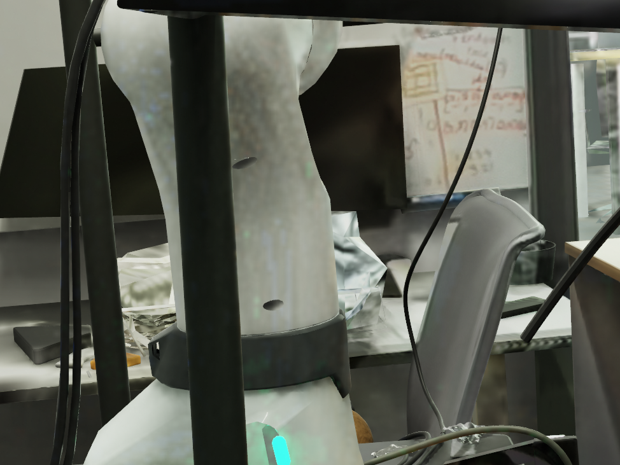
Taking depth into account, the office chair near (455, 343) and the point at (285, 182) are one hundred fifty-two centimetres apart.
The estimated depth of the office chair near (455, 343) from the camera is two hundred forty-two centimetres.
In camera coordinates, the point at (288, 176) has a depth of ninety-four centimetres.
The range from the camera to the point at (253, 255) is ninety-four centimetres.
The point at (456, 266) lies at roughly two hundred fifty-two centimetres from the camera.
The point at (454, 272) has a depth from the camera of two hundred fifty-three centimetres.
The point at (91, 15) lies at roughly ninety centimetres from the camera.
Between the point at (285, 182) and the point at (214, 392), the one that comes first in depth is the point at (214, 392).
